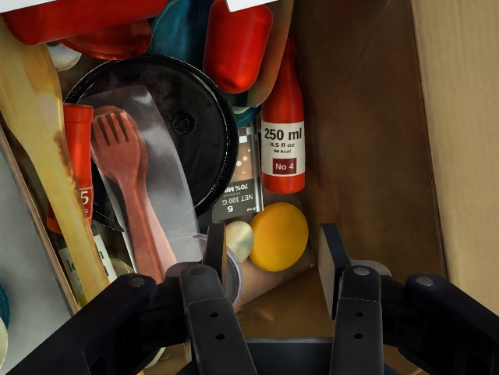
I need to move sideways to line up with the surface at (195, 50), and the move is 4.7 cm to the left.
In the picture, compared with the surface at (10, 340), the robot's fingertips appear higher.
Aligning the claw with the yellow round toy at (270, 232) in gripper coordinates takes 0.8 cm to the right and 8.5 cm down.
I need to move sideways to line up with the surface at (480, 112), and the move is 11.5 cm to the right.
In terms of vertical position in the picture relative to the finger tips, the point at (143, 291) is further down.
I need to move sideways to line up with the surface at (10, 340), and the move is 18.3 cm to the left.
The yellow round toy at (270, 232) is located 20.8 cm from the end effector's fingertips.
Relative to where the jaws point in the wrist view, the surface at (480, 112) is 3.7 cm up.
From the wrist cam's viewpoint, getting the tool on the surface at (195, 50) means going up.
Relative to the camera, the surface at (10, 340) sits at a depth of 36.6 cm.
